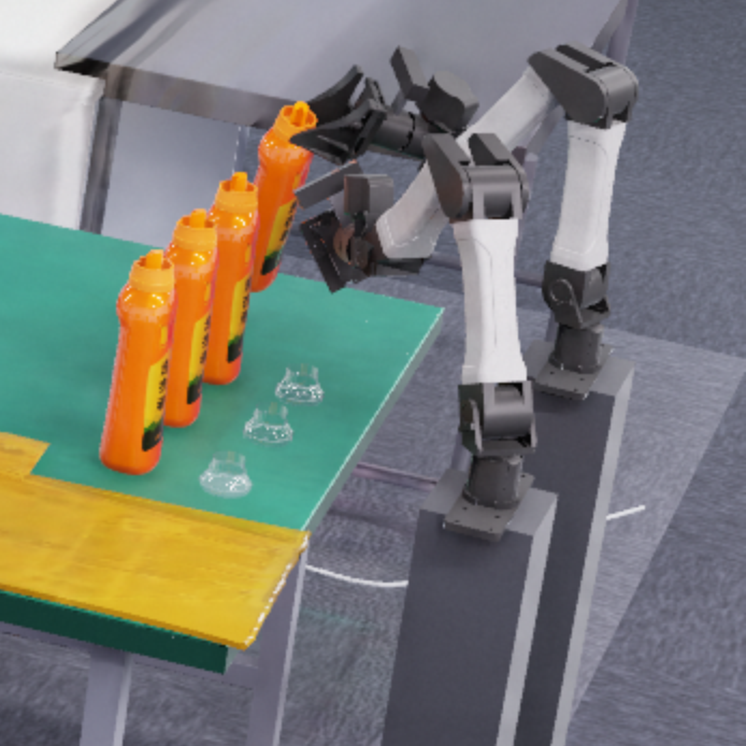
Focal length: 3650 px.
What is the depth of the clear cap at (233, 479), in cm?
448.6
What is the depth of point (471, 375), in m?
4.340
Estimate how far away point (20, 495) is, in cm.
437.9
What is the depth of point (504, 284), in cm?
433.5
